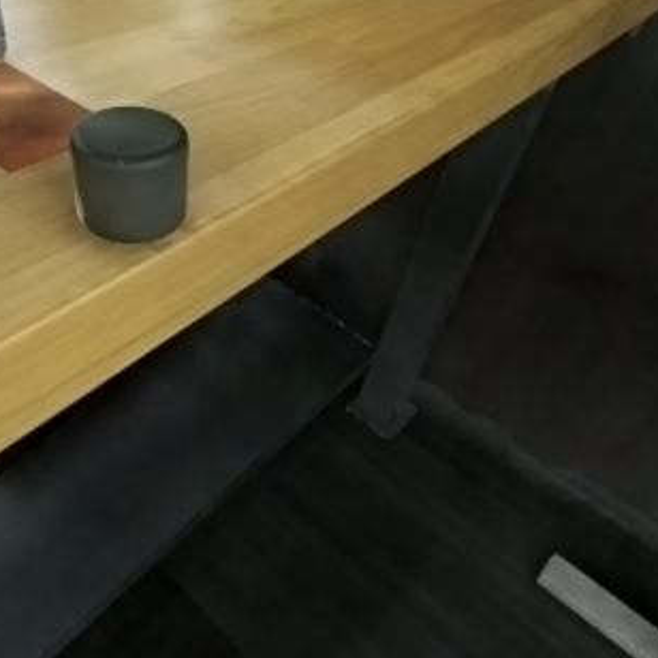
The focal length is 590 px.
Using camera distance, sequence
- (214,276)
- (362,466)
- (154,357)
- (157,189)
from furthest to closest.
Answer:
(362,466)
(154,357)
(214,276)
(157,189)

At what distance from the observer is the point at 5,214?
148 millimetres

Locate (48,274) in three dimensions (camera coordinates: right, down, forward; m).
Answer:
(-0.070, -0.014, 0.136)

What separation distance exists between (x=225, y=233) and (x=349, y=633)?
792mm

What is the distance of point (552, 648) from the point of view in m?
0.89

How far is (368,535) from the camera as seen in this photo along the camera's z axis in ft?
3.07

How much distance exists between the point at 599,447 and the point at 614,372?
164 millimetres

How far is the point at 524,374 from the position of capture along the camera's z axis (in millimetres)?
1010

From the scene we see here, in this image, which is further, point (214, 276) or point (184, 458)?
point (184, 458)

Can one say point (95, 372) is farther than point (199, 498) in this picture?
No

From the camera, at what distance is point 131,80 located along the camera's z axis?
0.21 metres

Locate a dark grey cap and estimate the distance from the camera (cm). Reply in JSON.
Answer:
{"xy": [122, 208], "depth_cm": 13.8}

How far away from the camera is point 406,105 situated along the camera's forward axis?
23.5 centimetres

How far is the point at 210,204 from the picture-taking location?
168mm

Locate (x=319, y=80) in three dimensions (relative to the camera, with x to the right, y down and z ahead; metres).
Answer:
(-0.006, -0.102, 0.239)

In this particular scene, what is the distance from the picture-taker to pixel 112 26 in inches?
9.68

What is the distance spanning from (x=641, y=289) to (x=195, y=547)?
0.69 meters

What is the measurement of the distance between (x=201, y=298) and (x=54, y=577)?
0.61 m
